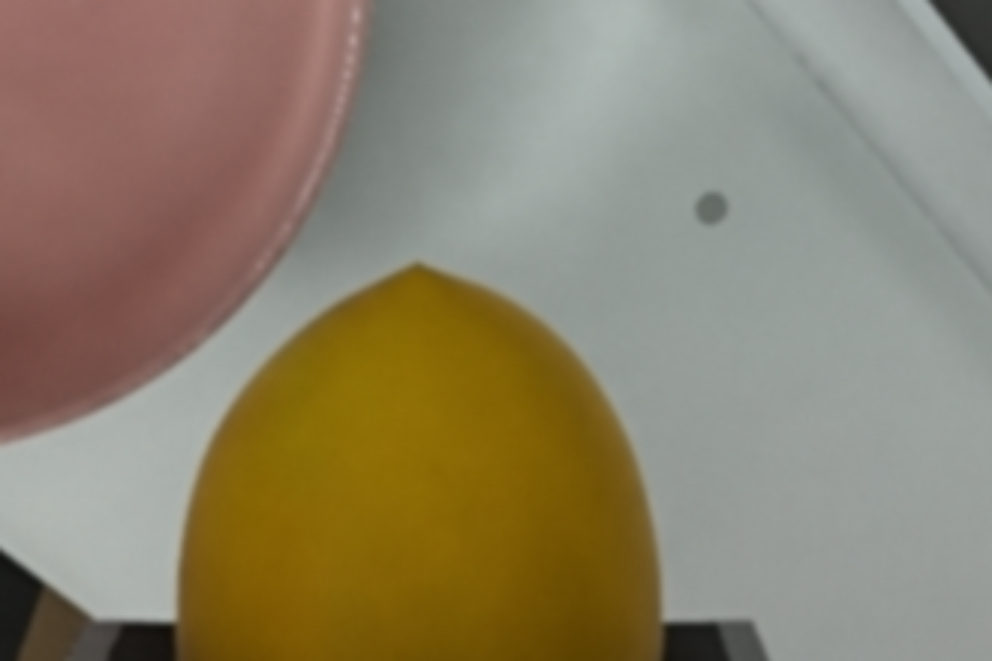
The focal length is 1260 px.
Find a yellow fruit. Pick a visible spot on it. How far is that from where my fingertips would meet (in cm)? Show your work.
Where the fingertips would meet: pixel (420, 657), depth ≈ 16.9 cm
Yellow fruit: pixel (335, 608), depth ≈ 12.7 cm
Forward = object depth − fingertip depth = 12.7 − 16.9 = -4.2 cm
Right of the fingertips ≈ -0.8 cm
Down from the fingertips ≈ -1.5 cm
Straight-line distance = √(forward² + right² + down²) = √((-4.2)² + (-0.8)² + (-1.5)²) = 4.5 cm
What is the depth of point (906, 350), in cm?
28.2
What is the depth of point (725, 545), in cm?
29.5
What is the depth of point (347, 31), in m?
0.171
